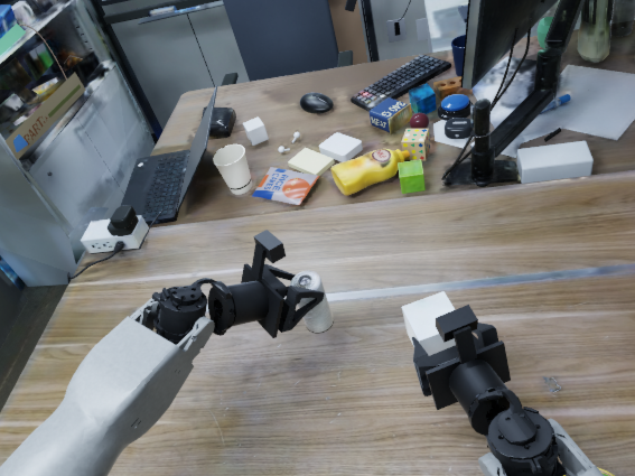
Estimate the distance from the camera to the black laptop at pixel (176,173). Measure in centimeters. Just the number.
152
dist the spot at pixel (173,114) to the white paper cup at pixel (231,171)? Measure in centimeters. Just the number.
59
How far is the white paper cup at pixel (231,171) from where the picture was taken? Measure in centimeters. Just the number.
135
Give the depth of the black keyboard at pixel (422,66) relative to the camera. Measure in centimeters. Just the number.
163
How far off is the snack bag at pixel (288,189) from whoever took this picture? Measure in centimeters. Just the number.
135
